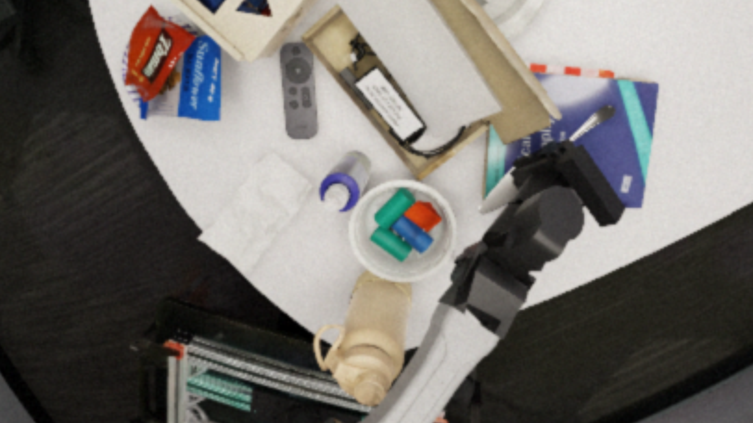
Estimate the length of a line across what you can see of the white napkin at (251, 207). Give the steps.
Actual size ≈ 9.1 cm
Opposite edges: (235, 195), (281, 229)
Apparent size = √((281 - 235)² + (229 - 195)²) = 57 px
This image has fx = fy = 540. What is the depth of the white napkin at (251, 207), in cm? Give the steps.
Distance = focal length × actual size / apparent size = 540 × 9.1 / 57 = 86.2 cm
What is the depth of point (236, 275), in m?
1.75
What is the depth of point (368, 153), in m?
0.79
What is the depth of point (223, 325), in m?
0.89
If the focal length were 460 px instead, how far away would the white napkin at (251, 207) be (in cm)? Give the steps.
Distance = focal length × actual size / apparent size = 460 × 9.1 / 57 = 73.4 cm
